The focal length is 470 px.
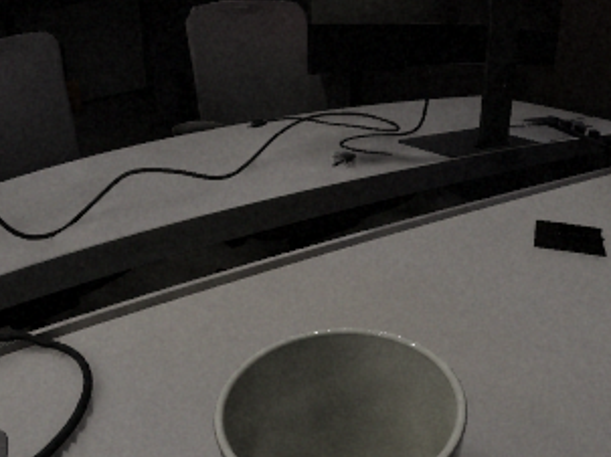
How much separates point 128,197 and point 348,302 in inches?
18.57

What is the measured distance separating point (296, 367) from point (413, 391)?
0.047 meters

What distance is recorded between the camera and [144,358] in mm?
328

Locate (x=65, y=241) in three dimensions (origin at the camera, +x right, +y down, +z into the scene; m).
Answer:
(-0.315, 0.011, 0.564)

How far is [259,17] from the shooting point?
1.578 m

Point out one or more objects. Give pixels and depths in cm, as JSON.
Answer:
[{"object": "small flat black rectangle", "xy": [577, 239], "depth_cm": 43.2}, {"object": "black mug", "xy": [334, 419], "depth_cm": 19.3}]

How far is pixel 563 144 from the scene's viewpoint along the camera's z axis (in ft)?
2.686

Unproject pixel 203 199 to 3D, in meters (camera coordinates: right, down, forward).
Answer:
(-0.144, -0.042, 0.654)

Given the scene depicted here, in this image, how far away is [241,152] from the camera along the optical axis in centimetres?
90.1

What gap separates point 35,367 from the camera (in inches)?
12.82

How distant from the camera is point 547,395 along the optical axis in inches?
9.82

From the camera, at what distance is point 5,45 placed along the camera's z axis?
122.5 cm

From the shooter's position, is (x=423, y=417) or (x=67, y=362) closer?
(x=423, y=417)

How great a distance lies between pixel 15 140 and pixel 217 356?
4.381ft

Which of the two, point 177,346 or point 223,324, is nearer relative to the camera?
point 177,346

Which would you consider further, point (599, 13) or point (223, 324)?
point (599, 13)

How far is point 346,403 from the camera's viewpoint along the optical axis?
7.46 inches

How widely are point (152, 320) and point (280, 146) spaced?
597 millimetres
